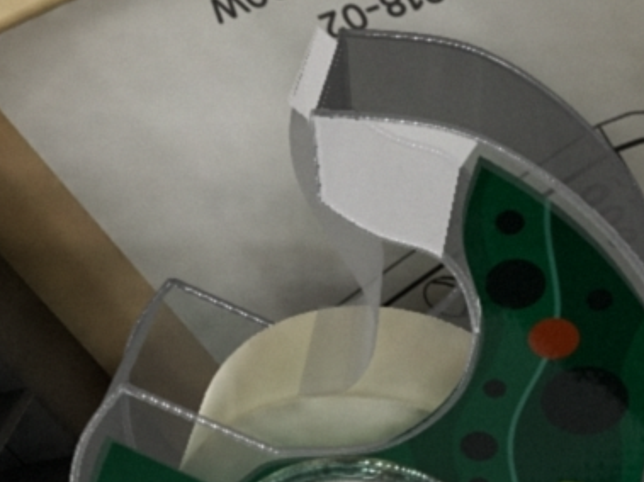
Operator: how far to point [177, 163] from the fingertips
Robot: 46 mm
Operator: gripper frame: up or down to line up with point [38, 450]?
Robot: down
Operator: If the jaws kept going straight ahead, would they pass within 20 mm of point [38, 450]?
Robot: nope
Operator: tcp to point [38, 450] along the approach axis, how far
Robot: 34 mm
